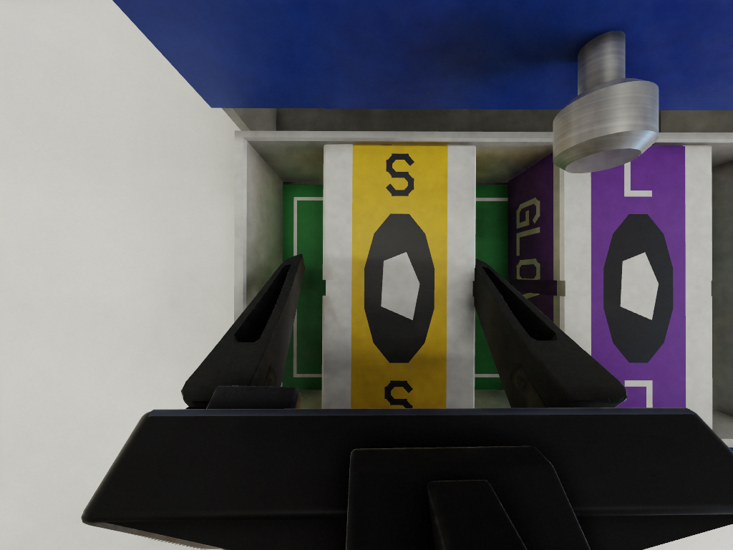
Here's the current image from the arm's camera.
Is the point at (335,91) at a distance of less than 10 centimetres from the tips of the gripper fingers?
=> Yes.
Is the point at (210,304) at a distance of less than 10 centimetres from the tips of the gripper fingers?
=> No.
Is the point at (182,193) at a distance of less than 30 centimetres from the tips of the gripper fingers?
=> Yes.
